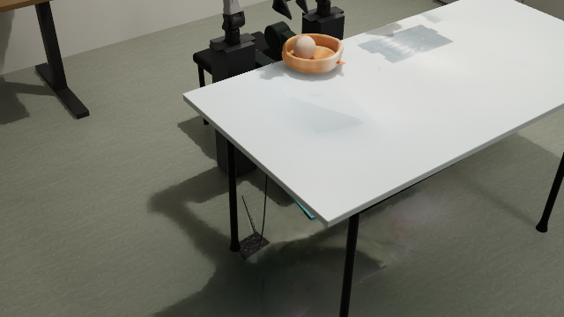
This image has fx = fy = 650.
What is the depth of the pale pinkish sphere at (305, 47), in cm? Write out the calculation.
Actual size ≈ 8.3 cm
Opposite edges: (292, 47), (315, 47)
Size in the image = 315 − 292 = 23 px
Distance = focal length × actual size ÷ size in the image = 650 × 8.3 ÷ 23 = 234.6 cm
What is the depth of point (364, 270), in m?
2.67
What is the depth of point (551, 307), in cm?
252.4
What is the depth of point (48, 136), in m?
3.40
